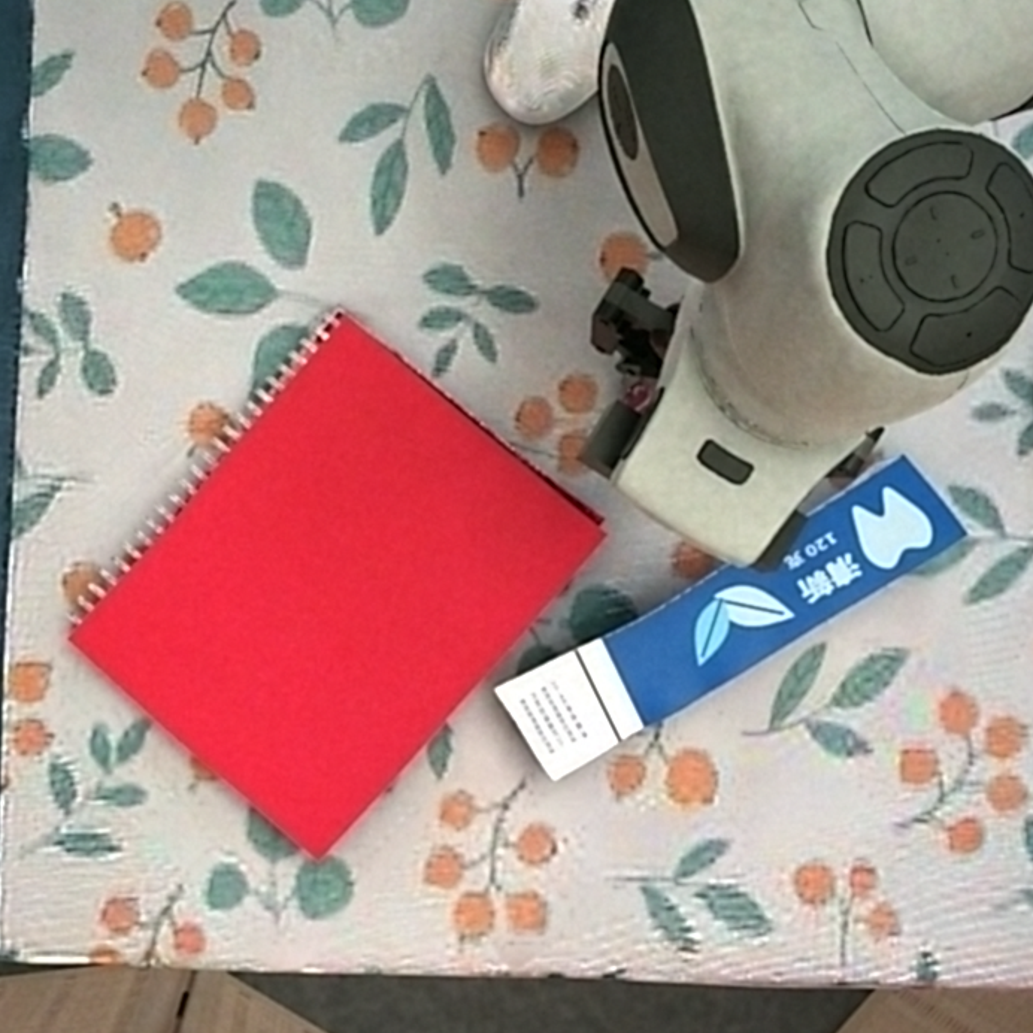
breadth of the red spiral notebook located at column 430, row 553: 8.4 in
